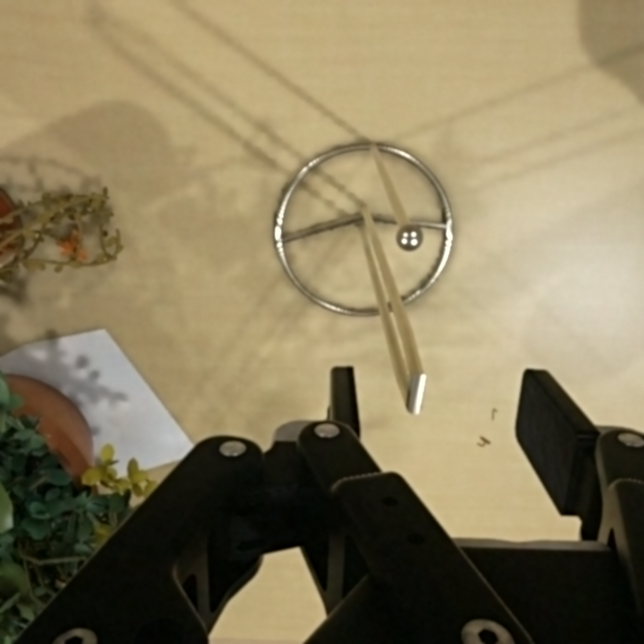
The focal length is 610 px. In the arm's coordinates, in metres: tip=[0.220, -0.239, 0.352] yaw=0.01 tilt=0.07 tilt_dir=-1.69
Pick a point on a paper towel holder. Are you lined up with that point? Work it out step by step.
Paper towel holder: pixel (414, 399)
Going straight down, the gripper lands at: (371, 190)
Gap right in the picture ≈ -0.002 m
Gap up in the picture ≈ -0.015 m
Picture right, in the arm's axes = (cos(yaw), sin(yaw)) = (cos(0.01), sin(0.01)) = (1.000, 0.010)
Picture up, in the arm's axes = (-sin(yaw), cos(yaw)) = (-0.010, 1.000)
Move = gap right × picture right + gap up × picture up = -0.002 × (1.000, 0.010) + (-0.015) × (-0.010, 1.000) = (-0.002, -0.015) m
New position = tip + move = (0.220, -0.239) + (-0.002, -0.015) = (0.218, -0.254) m
Distance to move = √((-0.002)² + (-0.015)²) = 0.015 m
Lined up (within 0.02 m)? 0.015 < 0.02, so yes
